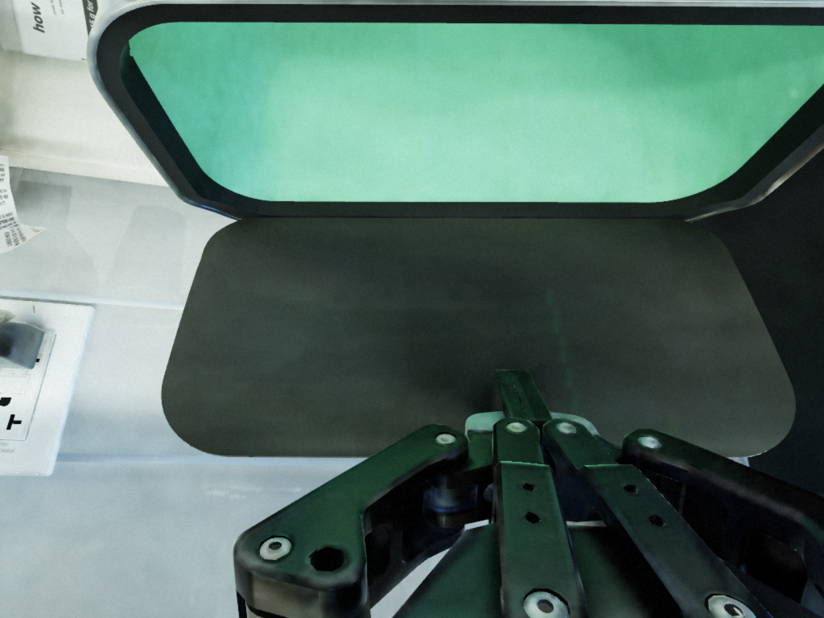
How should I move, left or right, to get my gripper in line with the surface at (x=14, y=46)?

Left

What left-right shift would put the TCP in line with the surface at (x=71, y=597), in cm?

22.9 centimetres left

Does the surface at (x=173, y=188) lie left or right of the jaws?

Left

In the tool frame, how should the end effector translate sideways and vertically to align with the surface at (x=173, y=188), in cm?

13.0 centimetres left, then 6.9 centimetres up

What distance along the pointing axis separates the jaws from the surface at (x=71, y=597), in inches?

2.6 inches

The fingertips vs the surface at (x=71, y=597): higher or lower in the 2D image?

Higher

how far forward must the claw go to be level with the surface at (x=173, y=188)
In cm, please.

4.6 centimetres

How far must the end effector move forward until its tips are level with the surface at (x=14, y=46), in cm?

24.0 centimetres

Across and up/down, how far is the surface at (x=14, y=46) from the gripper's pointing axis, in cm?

33.0 centimetres left, then 16.4 centimetres up

